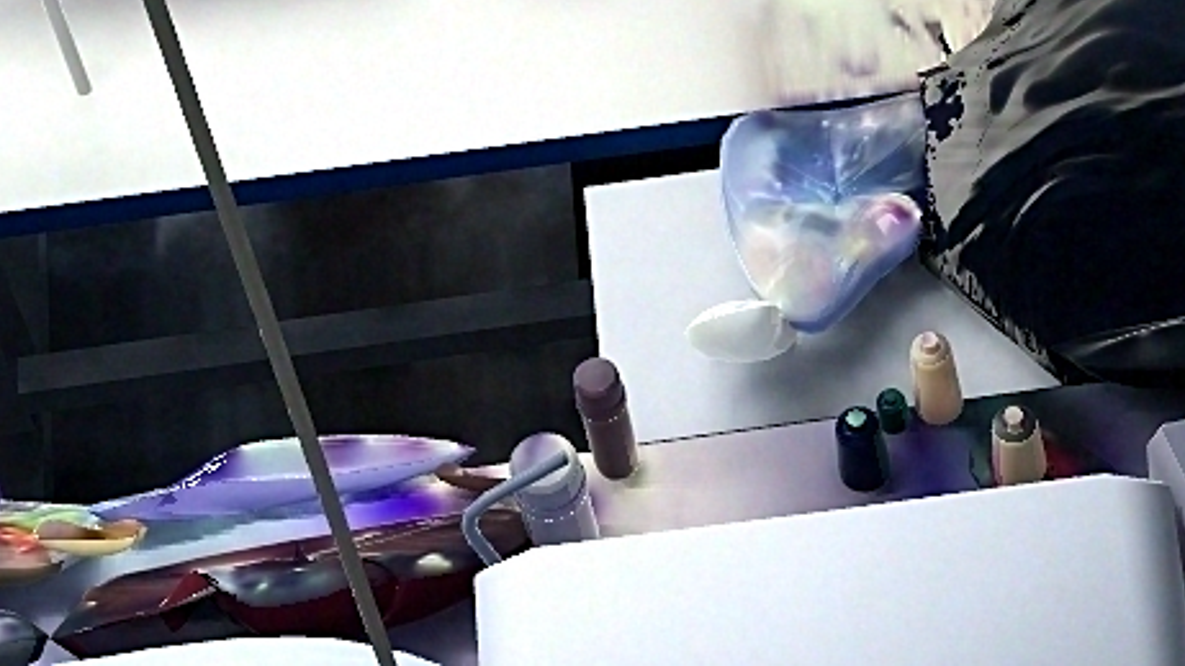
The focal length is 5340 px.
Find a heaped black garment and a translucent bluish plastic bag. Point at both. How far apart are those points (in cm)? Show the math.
Heaped black garment: at (1168, 183), depth ≈ 409.9 cm
Translucent bluish plastic bag: at (821, 237), depth ≈ 417.0 cm
Gap across the image ≈ 26.6 cm
Depth gap = 417.0 - 409.9 = 7.1 cm
Distance = sqrt(gap across the image^2 + depth gap^2) = sqrt(26.6^2 + 7.1^2) = 27.5 cm
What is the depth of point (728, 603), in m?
3.740
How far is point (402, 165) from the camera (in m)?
4.342
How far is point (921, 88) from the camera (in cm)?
429.9
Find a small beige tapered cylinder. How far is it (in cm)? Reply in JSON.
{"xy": [1011, 464], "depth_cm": 403.8}
